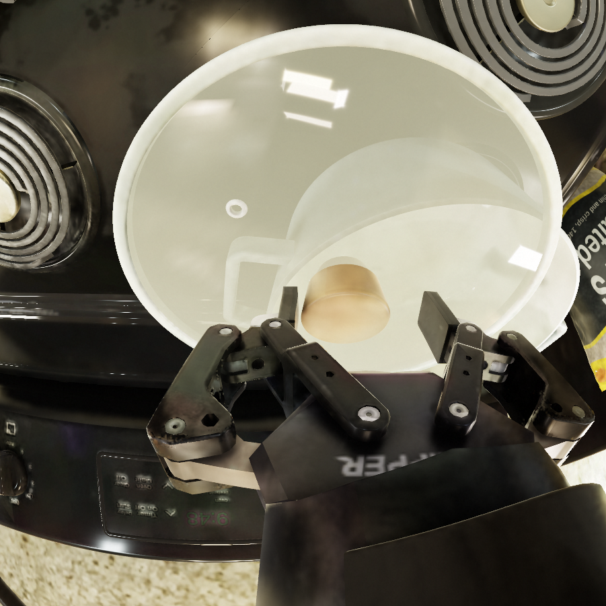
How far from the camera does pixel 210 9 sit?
125 millimetres

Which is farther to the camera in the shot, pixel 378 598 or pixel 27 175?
pixel 27 175

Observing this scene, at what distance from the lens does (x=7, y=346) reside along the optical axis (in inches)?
10.95

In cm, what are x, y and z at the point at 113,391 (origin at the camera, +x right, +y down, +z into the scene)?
(-21.6, 9.9, 30.5)

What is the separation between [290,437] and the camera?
75 mm

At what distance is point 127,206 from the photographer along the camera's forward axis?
0.12 metres

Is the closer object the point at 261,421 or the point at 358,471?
the point at 358,471

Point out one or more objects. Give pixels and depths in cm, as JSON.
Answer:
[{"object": "range knob", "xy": [8, 474], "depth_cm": 18.7}]

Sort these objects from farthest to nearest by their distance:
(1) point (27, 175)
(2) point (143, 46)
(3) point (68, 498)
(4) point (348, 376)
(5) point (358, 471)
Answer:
(3) point (68, 498)
(1) point (27, 175)
(2) point (143, 46)
(4) point (348, 376)
(5) point (358, 471)

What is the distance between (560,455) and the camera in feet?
0.24

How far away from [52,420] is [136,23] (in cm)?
35.0

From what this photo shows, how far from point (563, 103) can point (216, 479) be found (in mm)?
350

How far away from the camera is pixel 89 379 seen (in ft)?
1.00

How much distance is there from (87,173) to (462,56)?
0.26 meters

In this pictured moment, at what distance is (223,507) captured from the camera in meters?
0.25

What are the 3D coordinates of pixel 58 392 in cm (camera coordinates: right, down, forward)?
(-27.6, 10.0, 27.2)

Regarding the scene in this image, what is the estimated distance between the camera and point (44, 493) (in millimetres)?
206
